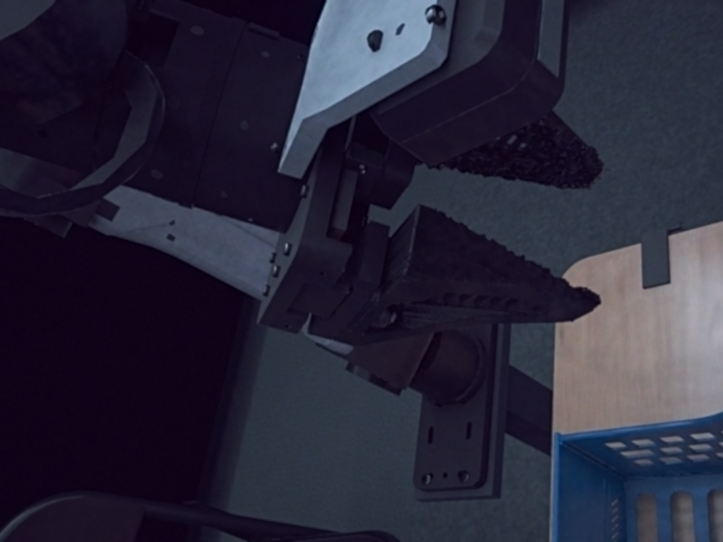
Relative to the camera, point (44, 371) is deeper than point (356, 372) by 94.7cm.
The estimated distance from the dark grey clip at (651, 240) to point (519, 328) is 82.9cm.
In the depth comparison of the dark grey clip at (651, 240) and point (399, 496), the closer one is the dark grey clip at (651, 240).
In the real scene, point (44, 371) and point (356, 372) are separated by 113.3cm, point to point.
